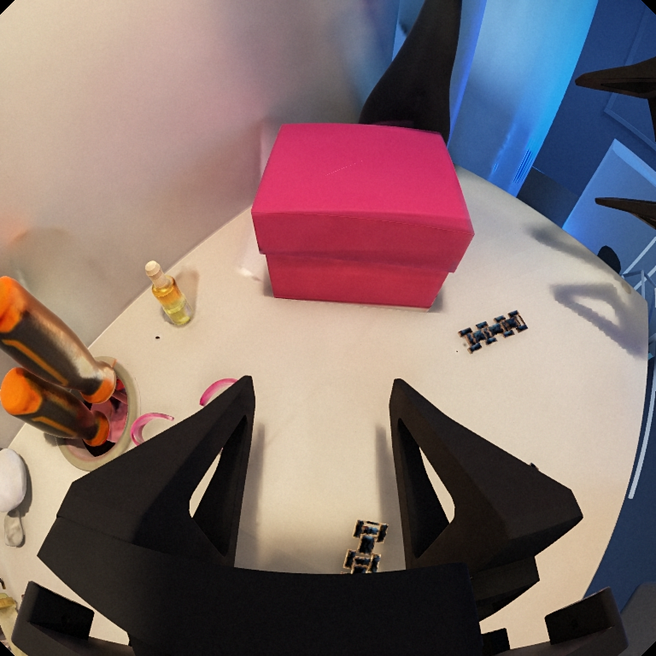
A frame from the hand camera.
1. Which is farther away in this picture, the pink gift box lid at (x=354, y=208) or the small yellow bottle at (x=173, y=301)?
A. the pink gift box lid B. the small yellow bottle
B.
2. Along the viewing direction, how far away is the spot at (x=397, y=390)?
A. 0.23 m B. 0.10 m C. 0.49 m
B.
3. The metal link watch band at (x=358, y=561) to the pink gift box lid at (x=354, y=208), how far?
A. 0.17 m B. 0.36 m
A.
